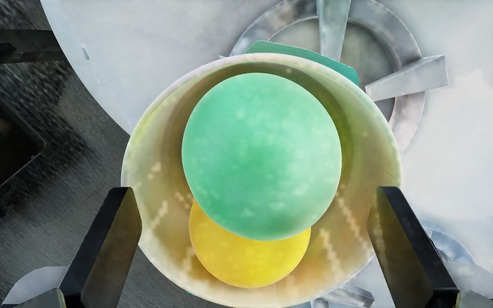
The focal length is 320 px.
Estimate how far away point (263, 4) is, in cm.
19.4
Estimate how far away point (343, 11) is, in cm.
17.1
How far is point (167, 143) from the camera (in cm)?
18.8
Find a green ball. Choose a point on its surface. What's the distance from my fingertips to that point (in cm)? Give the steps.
Where the fingertips would meet: pixel (254, 183), depth: about 11.8 cm
Green ball: pixel (275, 170), depth: about 9.3 cm
Ahead = object depth - fingertip depth = 9.3 - 11.8 = -2.5 cm
Right of the fingertips: about 0.6 cm
Down from the fingertips: about -0.6 cm
Distance = sqrt(ahead^2 + right^2 + down^2) = sqrt((-2.5)^2 + 0.6^2 + (-0.6)^2) = 2.6 cm
